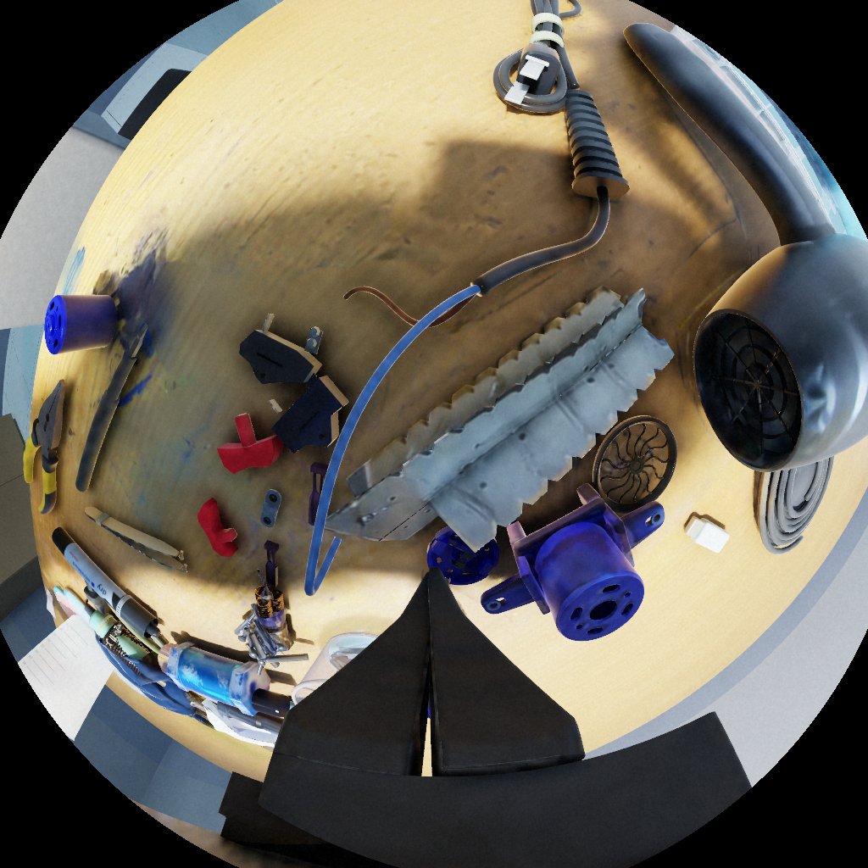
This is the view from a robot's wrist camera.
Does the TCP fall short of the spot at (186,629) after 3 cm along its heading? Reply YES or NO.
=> NO
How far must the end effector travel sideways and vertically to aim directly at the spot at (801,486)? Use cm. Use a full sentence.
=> Aiming the tool tip at the spot at (801,486) without moving forward requires 22.0 cm right and 2.0 cm up.
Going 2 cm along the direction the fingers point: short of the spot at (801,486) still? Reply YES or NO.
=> NO
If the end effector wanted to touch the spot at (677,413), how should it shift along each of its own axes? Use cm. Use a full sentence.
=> The gripper-frame move from the fingertips to the spot at (677,413) is 9.7 cm right, 5.7 cm up and 2.1 cm forward.
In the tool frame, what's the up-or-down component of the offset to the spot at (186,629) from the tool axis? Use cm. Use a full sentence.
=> In the end effector frame, the vertical misalignment between the approach axis and the spot at (186,629) is 9.6 cm down.
